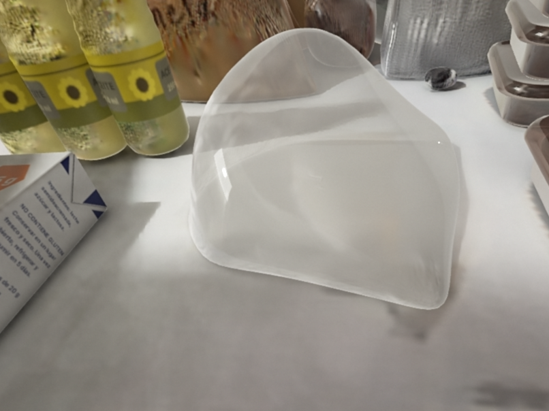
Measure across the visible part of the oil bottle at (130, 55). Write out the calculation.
True size ≈ 4.7 cm
Edge pixels: (92, 71), (162, 43)
Apparent size = √((162 - 92)² + (71 - 43)²) = 75 px
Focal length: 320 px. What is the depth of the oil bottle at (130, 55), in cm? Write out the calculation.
Depth = focal length · true size / apparent size = 320 · 4.7 / 75 = 20.1 cm
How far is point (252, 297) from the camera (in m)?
0.13
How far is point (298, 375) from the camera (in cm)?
10.8
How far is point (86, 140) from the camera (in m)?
0.23
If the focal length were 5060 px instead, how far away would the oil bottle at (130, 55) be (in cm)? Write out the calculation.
Depth = focal length · true size / apparent size = 5060 · 4.7 / 75 = 317.1 cm
